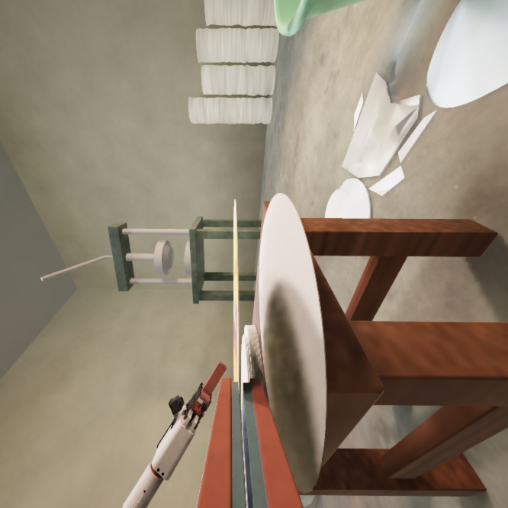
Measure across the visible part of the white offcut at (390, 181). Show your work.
Real size ≈ 7.8 cm
Edge pixels: (375, 192), (403, 172)
Apparent size = sqrt((403 - 375)^2 + (192 - 172)^2) = 34 px
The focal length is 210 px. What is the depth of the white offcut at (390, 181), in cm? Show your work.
Depth = focal length * real size / apparent size = 210 * 7.8 / 34 = 48.2 cm
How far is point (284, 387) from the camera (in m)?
0.15
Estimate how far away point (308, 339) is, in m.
0.10
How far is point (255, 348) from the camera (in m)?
0.32
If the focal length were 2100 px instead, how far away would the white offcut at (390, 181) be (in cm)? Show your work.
Depth = focal length * real size / apparent size = 2100 * 7.8 / 34 = 481.8 cm
